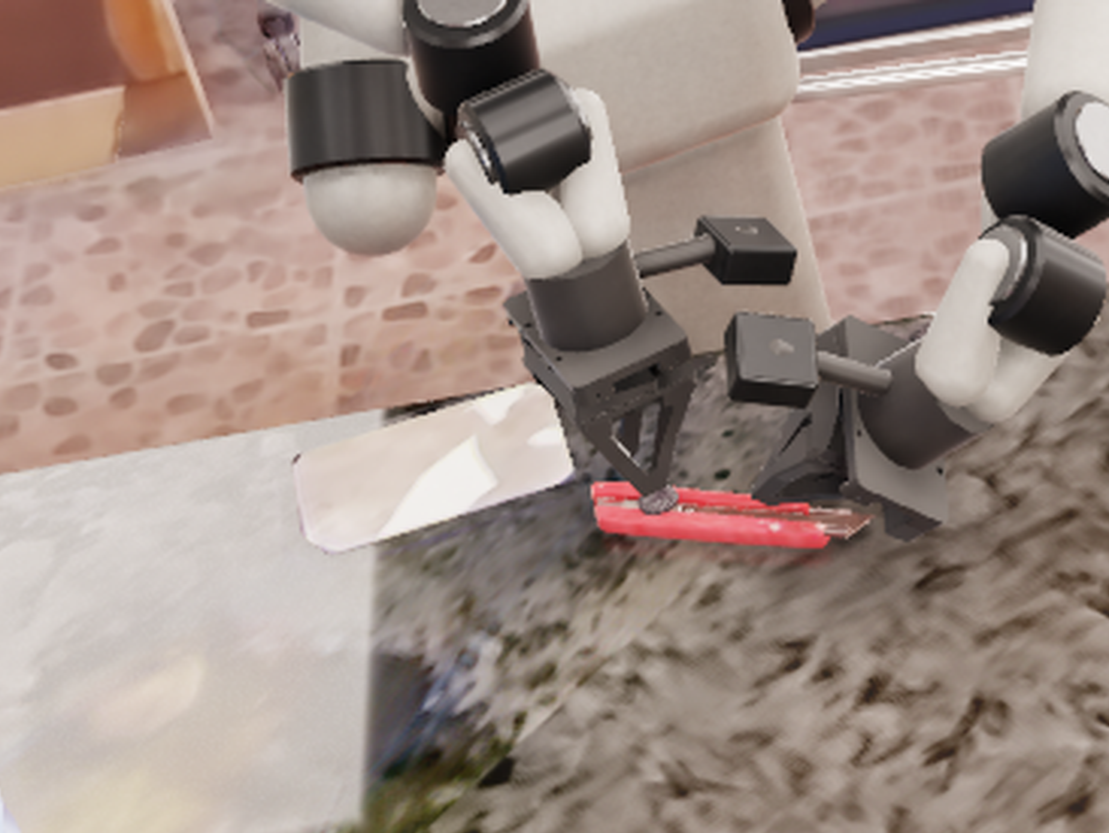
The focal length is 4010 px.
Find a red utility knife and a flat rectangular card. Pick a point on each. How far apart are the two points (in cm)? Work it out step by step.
Red utility knife: pixel (692, 522), depth ≈ 210.8 cm
Flat rectangular card: pixel (462, 440), depth ≈ 223.2 cm
Difference across the image ≈ 13.5 cm
Depth difference = 223.2 − 210.8 = 12.4 cm
Total distance = √(difference across the image² + depth difference²) = √(13.5² + 12.4²) = 18.3 cm
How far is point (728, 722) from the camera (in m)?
1.995
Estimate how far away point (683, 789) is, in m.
1.964
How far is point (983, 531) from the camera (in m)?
2.065
